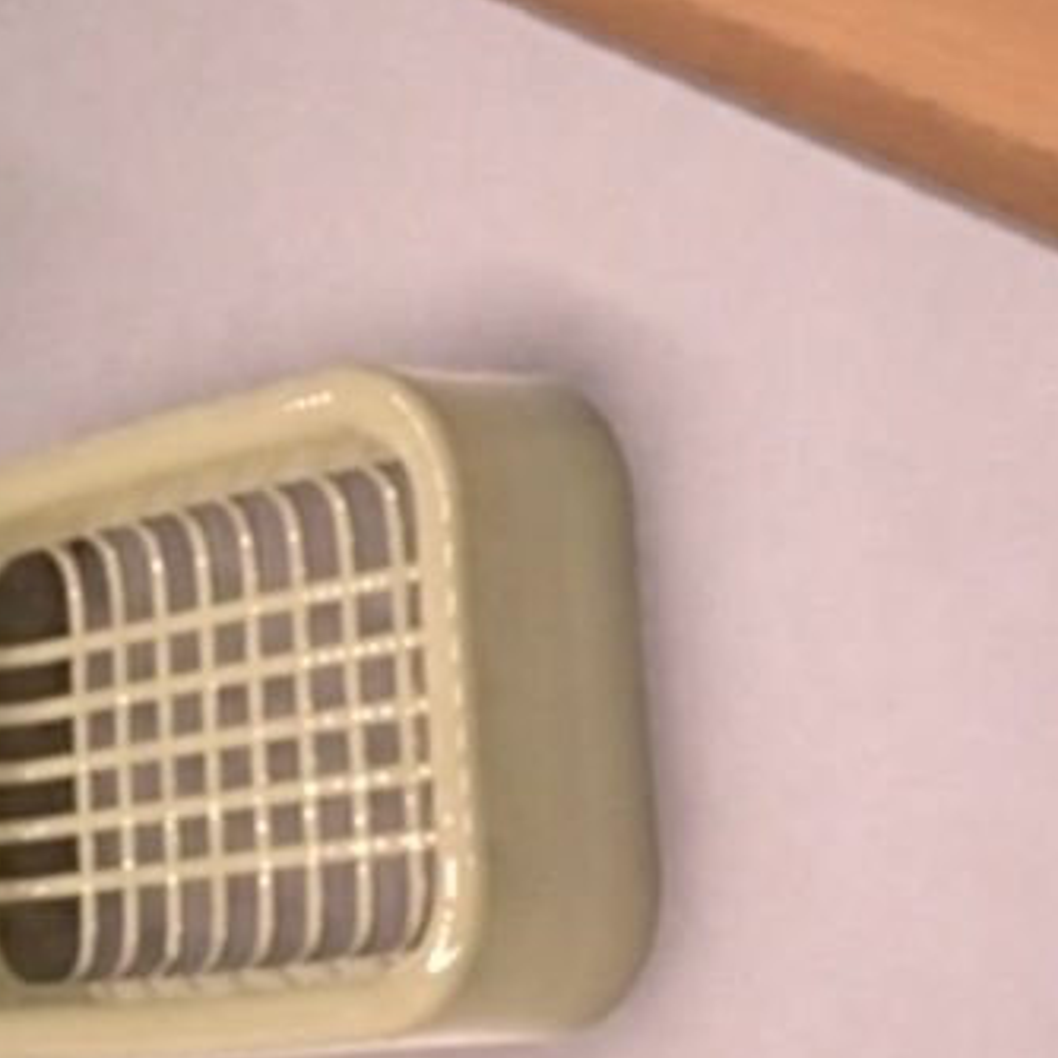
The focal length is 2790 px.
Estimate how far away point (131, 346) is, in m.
0.438
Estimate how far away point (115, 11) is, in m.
0.448
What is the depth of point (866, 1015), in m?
0.335
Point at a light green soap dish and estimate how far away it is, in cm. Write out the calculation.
Position in the image: (514, 736)
Edges: (244, 393), (284, 1054)
Size in pixels = sqrt((284 - 244)^2 + (1054 - 393)^2) = 662 px
True size: about 8.6 cm
Distance = focal length * true size / size in pixels = 2790 * 8.6 / 662 = 36.2 cm
